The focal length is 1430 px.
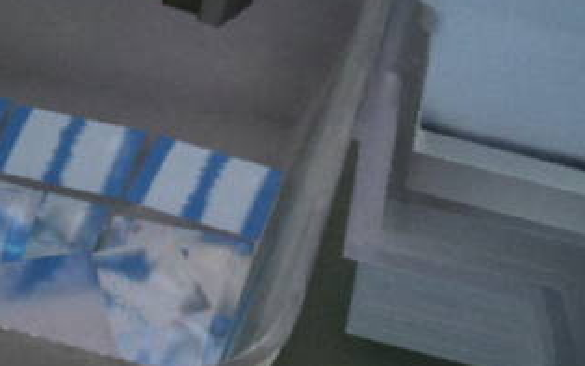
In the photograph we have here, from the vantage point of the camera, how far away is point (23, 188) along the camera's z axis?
309 millimetres

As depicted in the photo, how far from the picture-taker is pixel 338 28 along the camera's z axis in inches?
12.42

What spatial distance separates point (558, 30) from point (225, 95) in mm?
123

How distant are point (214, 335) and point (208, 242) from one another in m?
0.024

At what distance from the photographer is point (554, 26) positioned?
9.13 inches

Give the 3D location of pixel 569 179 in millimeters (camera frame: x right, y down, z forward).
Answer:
(41, -1, 216)

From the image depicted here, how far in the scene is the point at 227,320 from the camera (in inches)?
11.43

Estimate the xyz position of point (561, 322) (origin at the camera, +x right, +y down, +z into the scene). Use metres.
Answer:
(0.043, 0.022, 0.229)

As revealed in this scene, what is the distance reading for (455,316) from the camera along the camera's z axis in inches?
11.04

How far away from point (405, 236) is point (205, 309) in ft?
0.214

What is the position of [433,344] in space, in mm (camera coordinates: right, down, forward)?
(28, 33, 292)

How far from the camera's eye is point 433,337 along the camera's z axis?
28.9 centimetres

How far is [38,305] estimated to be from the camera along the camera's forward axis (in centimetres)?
27.8

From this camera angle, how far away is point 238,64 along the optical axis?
33.3 cm

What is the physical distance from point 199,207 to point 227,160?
0.052 ft

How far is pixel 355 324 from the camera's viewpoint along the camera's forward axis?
294 mm

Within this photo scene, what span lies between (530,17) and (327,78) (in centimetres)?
9.1
